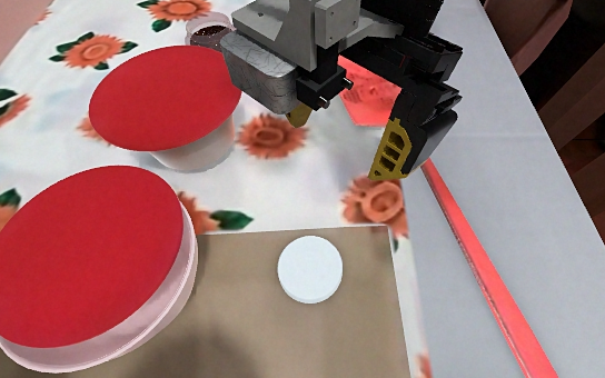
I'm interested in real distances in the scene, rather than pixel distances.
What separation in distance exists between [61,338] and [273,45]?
0.657 feet

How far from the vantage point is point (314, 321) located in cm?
25.7

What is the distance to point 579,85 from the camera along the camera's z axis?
0.309 meters

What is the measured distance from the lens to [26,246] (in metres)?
0.221

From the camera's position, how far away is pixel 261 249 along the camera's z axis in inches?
11.49

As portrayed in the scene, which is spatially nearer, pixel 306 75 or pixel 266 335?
pixel 306 75

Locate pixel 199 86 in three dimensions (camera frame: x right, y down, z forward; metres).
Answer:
(-0.095, -0.096, 0.295)

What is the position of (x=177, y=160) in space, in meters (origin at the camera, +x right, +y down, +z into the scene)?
(-0.118, -0.027, 0.304)

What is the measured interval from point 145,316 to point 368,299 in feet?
0.586

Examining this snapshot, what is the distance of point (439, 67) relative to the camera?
6.11 inches

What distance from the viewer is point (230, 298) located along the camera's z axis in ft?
0.891

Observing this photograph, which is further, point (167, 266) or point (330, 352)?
point (330, 352)

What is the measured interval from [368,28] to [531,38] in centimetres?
39.0

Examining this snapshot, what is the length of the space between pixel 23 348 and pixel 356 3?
26.2cm

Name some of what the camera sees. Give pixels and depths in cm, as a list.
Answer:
- white jar lid (315, 284): 26.1 cm
- red-lidded tub (47, 270): 21.2 cm
- dining chair (602, 87): 29.3 cm

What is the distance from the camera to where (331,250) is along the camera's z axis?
27.4 cm

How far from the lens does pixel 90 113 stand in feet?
0.926

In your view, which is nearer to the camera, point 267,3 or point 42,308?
point 267,3
